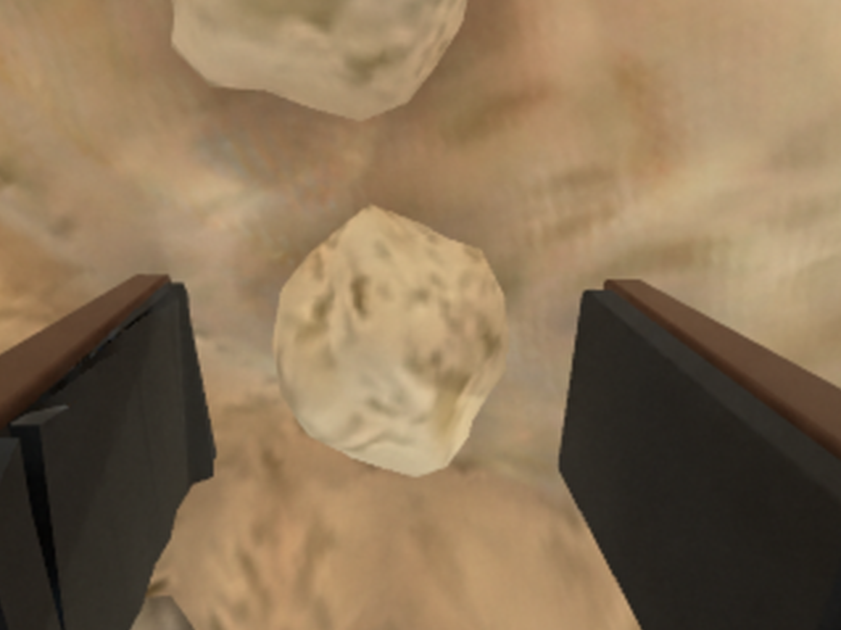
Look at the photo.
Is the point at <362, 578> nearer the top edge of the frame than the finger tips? No.
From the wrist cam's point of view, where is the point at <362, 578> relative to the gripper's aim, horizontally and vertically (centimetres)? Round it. Left 0 centimeters, then down 4 centimeters.
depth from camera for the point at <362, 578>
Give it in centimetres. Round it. 8 centimeters.
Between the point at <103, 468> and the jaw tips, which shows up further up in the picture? The jaw tips.
